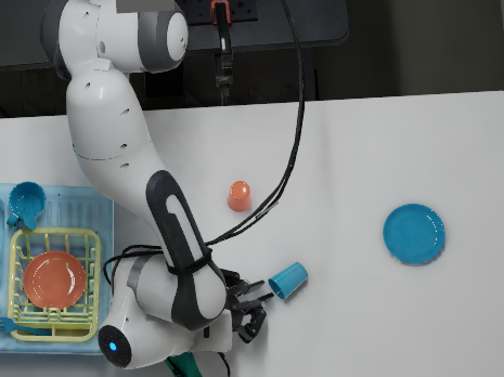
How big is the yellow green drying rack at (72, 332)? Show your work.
True span ≈ 18.4 cm
Edge pixels: (52, 343), (56, 227)
Span in the image = √((56 − 52)² + (343 − 227)²) = 116 px
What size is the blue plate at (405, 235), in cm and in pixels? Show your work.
True span ≈ 9.9 cm
Edge pixels: (382, 233), (445, 233)
Span in the image = 445 − 382 = 63 px
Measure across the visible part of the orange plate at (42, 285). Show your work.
True span ≈ 9.8 cm
Edge pixels: (22, 280), (85, 280)
Span in the image = 85 − 22 = 63 px
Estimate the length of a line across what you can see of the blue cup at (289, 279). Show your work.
True span ≈ 6.4 cm
Edge pixels: (273, 291), (305, 269)
Span in the image = √((305 − 273)² + (291 − 269)²) = 39 px
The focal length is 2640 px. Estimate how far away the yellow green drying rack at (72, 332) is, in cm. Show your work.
Depth = focal length × true span ÷ span in the image = 2640 × 18.4 ÷ 116 = 418.8 cm
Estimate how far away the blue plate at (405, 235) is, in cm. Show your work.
Depth = focal length × true span ÷ span in the image = 2640 × 9.9 ÷ 63 = 414.9 cm
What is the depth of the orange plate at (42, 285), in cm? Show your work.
Depth = focal length × true span ÷ span in the image = 2640 × 9.8 ÷ 63 = 410.7 cm
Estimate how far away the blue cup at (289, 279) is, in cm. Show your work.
Depth = focal length × true span ÷ span in the image = 2640 × 6.4 ÷ 39 = 433.2 cm
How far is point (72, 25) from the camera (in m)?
3.745
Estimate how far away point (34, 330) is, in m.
4.067
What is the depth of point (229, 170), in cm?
423.4
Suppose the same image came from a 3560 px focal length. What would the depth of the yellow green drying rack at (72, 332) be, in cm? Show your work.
Depth = focal length × true span ÷ span in the image = 3560 × 18.4 ÷ 116 = 564.7 cm
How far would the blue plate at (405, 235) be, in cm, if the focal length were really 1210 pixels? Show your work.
Depth = focal length × true span ÷ span in the image = 1210 × 9.9 ÷ 63 = 190.1 cm
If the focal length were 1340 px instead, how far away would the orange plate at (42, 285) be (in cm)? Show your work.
Depth = focal length × true span ÷ span in the image = 1340 × 9.8 ÷ 63 = 208.4 cm
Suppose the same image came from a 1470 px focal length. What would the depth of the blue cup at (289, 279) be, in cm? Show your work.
Depth = focal length × true span ÷ span in the image = 1470 × 6.4 ÷ 39 = 241.2 cm
